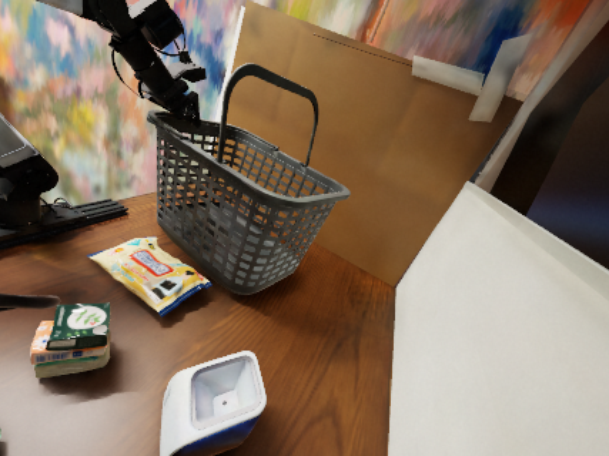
Operator: Is it the spot at pixel 475,163 or the orange pack near 34,351 that's closer to the camera?
Robot: orange pack near 34,351
Operator: Estimate the real-world distance between the teal green pack near 90,364 and the grey plastic basket near 254,260. Measure in cm. A rough figure will do. Just the number.
Robot: 28
Operator: What's the depth of the teal green pack near 90,364 in this frame? Measure in cm. A rough figure will do. Just the number.
Robot: 36
Operator: How much distance separates the camera from the grey plastic basket near 254,260? Measure in cm. A rough figure will do. Just the number.
Robot: 52
